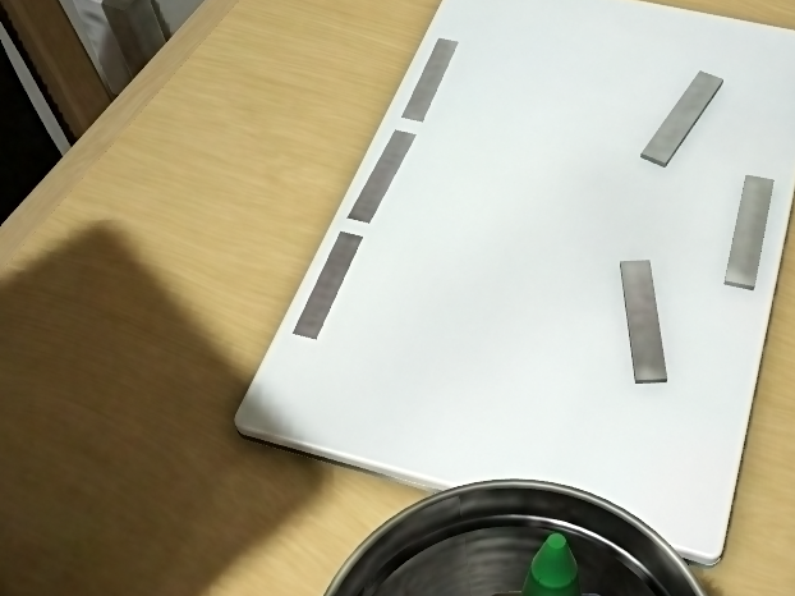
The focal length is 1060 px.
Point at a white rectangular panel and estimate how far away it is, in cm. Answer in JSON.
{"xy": [536, 340], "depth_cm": 44.8}
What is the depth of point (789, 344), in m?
0.46
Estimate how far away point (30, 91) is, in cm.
112.2
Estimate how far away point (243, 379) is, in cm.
45.4
